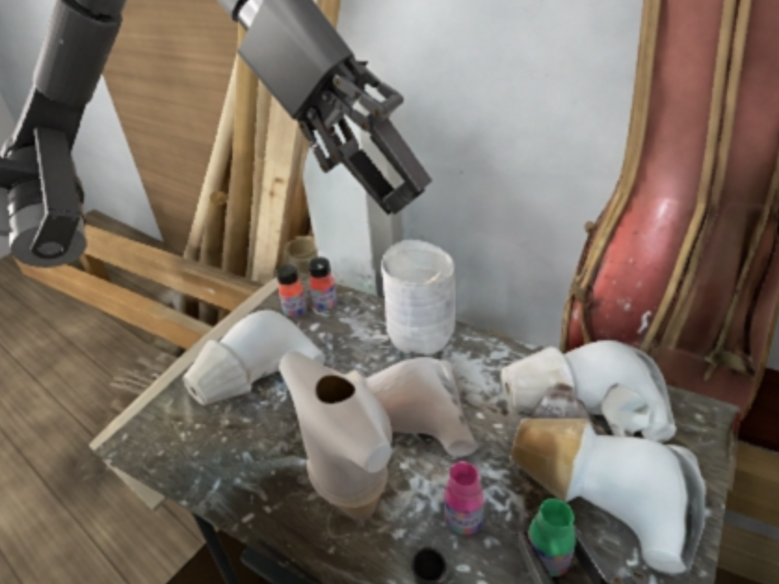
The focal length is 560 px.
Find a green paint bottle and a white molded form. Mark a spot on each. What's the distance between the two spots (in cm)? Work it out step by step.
Green paint bottle: pixel (556, 516), depth ≈ 51.7 cm
White molded form: pixel (324, 398), depth ≈ 56.2 cm
Difference in the image plane ≈ 23.6 cm
Depth difference = 56.2 - 51.7 = 4.5 cm
Distance = √(difference in the image plane² + depth difference²) = √(23.6² + 4.5²) = 24.0 cm
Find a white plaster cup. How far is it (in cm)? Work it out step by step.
Pixel: (415, 305)
Opposite edges: (418, 240), (418, 352)
Span in pixels = 352 - 240 = 112 px
Physical span ≈ 15.8 cm
Depth = focal length · physical span / span in pixels = 560 · 15.8 / 112 = 79.0 cm
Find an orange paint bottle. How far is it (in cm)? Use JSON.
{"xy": [289, 304], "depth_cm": 89.7}
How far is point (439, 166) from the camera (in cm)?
106.2
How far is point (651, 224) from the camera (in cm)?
72.1
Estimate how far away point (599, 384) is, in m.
0.634
